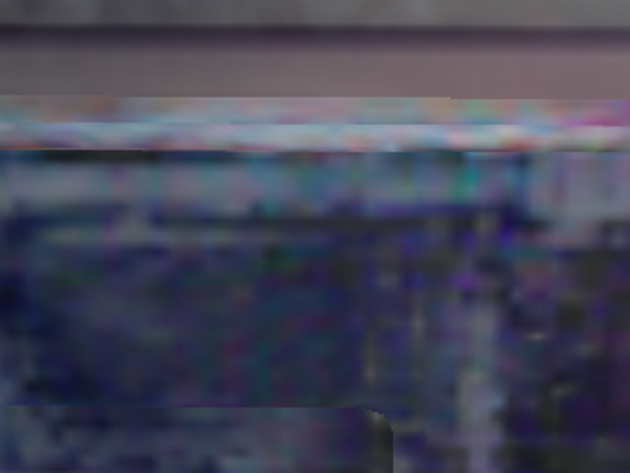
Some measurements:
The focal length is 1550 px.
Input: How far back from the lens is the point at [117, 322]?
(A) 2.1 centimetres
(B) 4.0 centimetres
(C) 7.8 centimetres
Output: (C) 7.8 centimetres
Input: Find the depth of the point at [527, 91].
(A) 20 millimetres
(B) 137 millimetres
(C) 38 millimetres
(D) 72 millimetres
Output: (D) 72 millimetres
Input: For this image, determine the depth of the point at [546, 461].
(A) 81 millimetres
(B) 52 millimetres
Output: (A) 81 millimetres
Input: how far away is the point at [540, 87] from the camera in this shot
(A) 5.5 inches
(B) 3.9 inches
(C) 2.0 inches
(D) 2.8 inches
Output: (D) 2.8 inches
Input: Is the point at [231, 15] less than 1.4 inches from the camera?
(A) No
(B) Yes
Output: (A) No
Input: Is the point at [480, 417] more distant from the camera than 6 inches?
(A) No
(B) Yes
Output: (A) No
